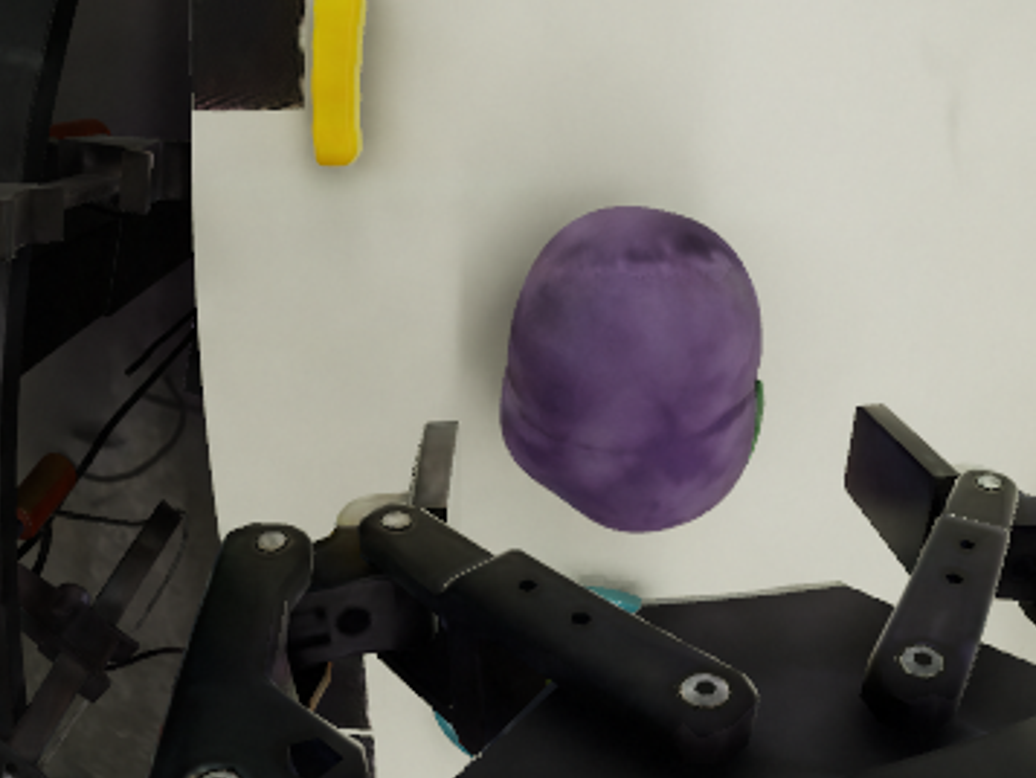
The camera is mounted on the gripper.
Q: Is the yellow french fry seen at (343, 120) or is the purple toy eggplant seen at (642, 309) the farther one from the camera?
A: the yellow french fry
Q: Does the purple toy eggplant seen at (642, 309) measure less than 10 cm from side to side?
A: yes
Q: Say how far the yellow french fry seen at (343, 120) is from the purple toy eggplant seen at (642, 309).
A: approximately 9.4 cm
